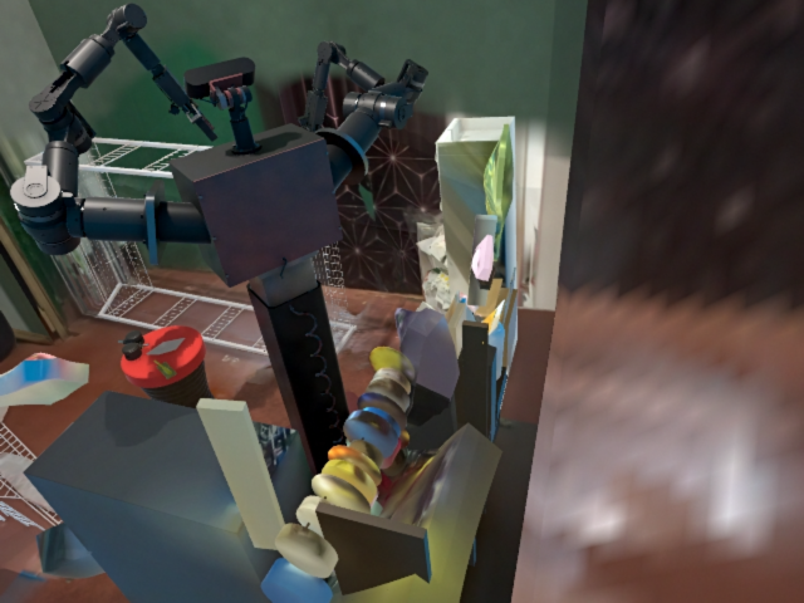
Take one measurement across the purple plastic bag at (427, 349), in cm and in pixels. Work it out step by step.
Physical size ~ 20.7 cm
Edge pixels: (420, 310), (435, 391)
Apparent size = sqrt((435 - 420)**2 + (391 - 310)**2) = 82 px
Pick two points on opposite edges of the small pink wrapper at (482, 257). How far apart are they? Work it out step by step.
Physical size ~ 9.4 cm
Edge pixels: (480, 278), (486, 235)
Apparent size = sqrt((486 - 480)**2 + (278 - 235)**2) = 43 px
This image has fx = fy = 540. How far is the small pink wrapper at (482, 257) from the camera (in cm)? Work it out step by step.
Distance from the camera = focal length * physical size / apparent size = 540 * 9.4 / 43 = 118.0 cm
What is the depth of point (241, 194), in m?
1.161
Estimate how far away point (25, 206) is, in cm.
103.0
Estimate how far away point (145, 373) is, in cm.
168.3
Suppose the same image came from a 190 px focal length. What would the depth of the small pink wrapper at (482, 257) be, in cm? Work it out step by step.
Distance from the camera = focal length * physical size / apparent size = 190 * 9.4 / 43 = 41.5 cm
